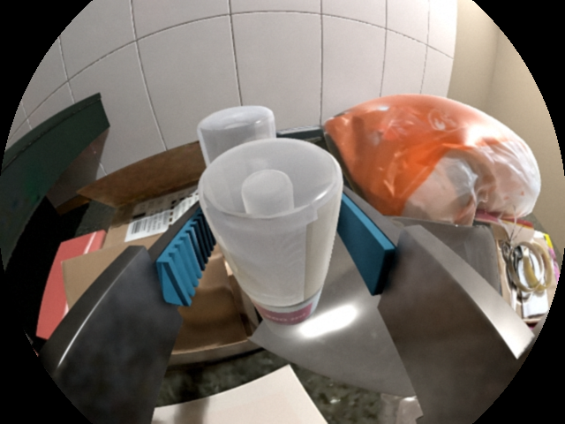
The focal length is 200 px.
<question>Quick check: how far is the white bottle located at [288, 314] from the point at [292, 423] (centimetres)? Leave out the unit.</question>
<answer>12.3</answer>
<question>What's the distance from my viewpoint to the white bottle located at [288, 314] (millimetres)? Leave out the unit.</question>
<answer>102</answer>
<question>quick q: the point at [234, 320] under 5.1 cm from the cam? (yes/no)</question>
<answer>No</answer>
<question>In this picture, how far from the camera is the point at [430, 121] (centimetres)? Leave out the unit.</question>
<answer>23.1</answer>
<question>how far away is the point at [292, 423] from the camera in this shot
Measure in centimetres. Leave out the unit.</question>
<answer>9.7</answer>
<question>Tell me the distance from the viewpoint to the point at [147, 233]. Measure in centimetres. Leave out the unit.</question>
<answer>18.7</answer>
